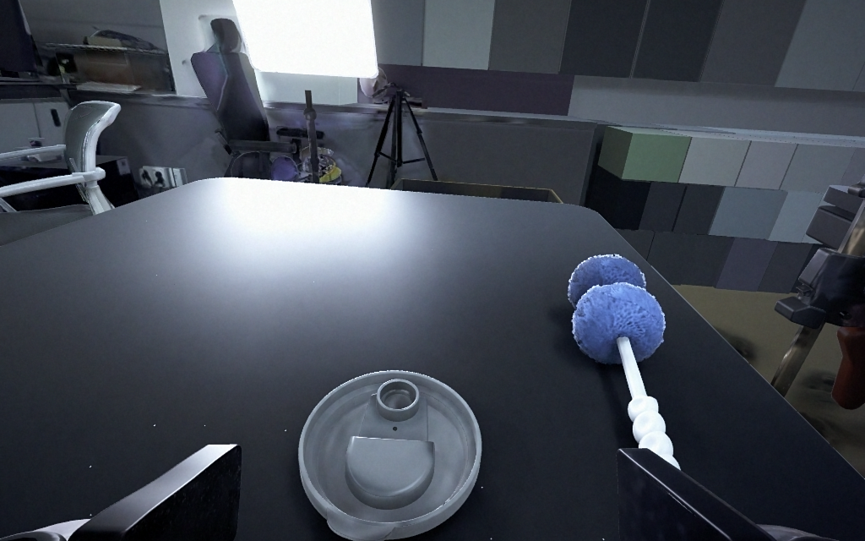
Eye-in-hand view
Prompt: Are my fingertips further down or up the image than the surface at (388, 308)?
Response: down

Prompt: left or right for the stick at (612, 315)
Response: right

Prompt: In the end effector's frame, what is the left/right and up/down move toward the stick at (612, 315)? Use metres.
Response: 0.119 m to the right / 0.030 m up

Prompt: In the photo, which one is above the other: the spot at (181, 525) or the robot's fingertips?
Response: the robot's fingertips

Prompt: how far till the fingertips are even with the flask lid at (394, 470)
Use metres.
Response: around 0.079 m

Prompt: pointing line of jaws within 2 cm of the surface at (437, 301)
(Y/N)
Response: N

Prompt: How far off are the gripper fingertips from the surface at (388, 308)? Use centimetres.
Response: around 24.0 cm

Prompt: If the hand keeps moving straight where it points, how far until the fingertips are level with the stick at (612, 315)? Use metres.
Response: around 0.155 m

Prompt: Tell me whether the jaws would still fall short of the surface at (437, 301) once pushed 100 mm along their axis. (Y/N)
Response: Y

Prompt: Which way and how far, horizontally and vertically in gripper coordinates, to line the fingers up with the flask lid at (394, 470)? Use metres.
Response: 0.015 m to the left / 0.035 m down

